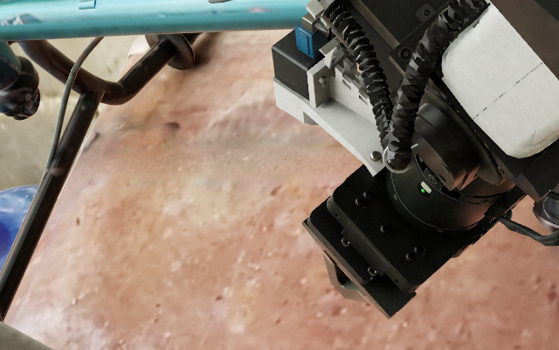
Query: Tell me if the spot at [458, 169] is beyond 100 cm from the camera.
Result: no
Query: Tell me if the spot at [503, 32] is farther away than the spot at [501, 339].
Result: no
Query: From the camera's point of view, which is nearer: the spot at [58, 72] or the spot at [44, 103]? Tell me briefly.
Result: The spot at [58, 72] is in front.
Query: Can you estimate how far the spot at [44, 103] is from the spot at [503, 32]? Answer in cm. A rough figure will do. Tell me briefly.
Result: Around 145 cm, point to point.
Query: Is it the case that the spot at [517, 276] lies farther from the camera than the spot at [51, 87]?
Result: no
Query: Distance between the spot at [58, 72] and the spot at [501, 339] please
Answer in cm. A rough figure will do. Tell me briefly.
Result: Estimated: 47 cm.
